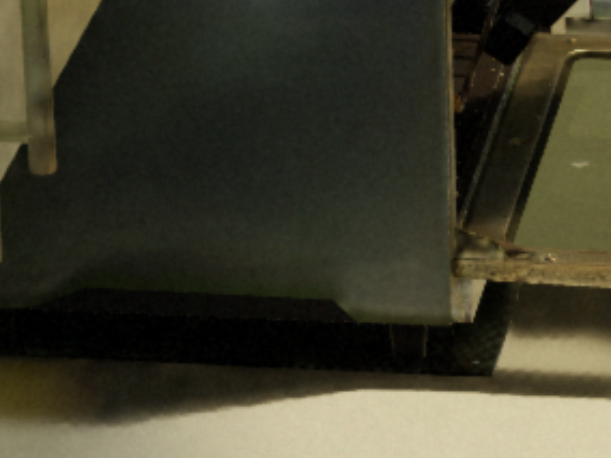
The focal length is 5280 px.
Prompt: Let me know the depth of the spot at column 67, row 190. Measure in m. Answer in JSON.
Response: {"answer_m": 3.0}

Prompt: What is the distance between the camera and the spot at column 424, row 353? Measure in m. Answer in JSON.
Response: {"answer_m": 3.0}

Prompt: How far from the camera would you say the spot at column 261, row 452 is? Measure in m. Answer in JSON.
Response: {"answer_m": 2.9}

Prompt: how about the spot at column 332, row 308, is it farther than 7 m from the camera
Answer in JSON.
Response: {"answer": false}

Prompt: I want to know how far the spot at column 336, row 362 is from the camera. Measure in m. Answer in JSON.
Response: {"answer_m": 3.0}

